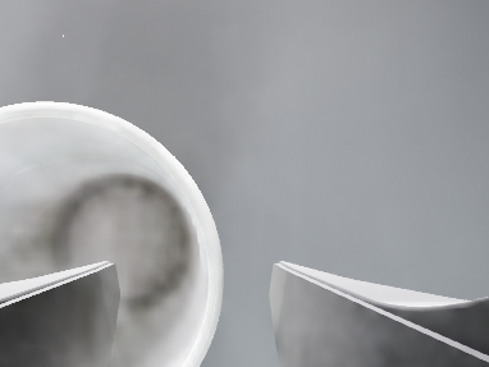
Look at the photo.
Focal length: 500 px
Prompt: Where does the surface at (1, 128) sit laterally compared with the fingertips?
A: 4.7 cm left
B: 4.7 cm right
Response: A

Prompt: Which way is the surface at (115, 347) from the gripper, left or right?
A: right
B: left
Response: B

Prompt: how far is the surface at (165, 301) off the gripper centerline, left or right?
Response: 1.5 cm left

Prompt: Question for the scene: gripper goes 1 cm ahead in its facing direction — is the surface at (1, 128) still beyond it?
A: No
B: Yes
Response: B

Prompt: In the approach direction, what's the distance between the fingertips and the surface at (115, 347)?
Response: 2.5 cm

